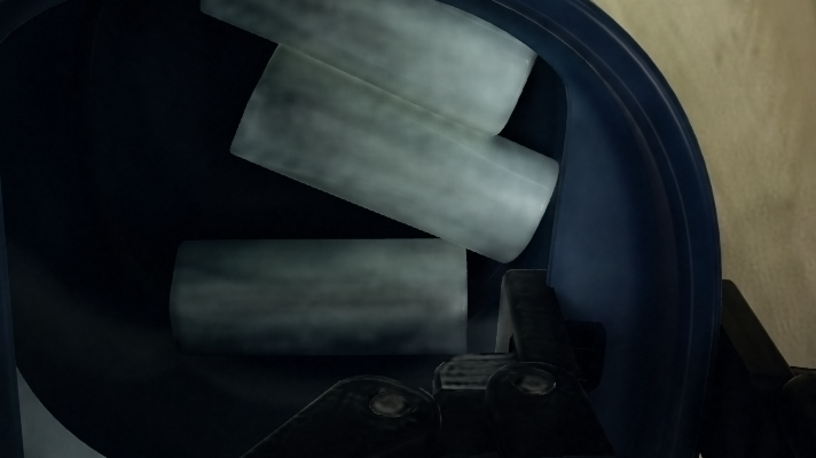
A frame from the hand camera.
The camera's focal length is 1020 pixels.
do i go right to grab the pale cylinder at [379, 156]?
no
The pale cylinder at [379, 156]: still ahead of the fingertips after they advance 38 mm in the direction they face?
yes
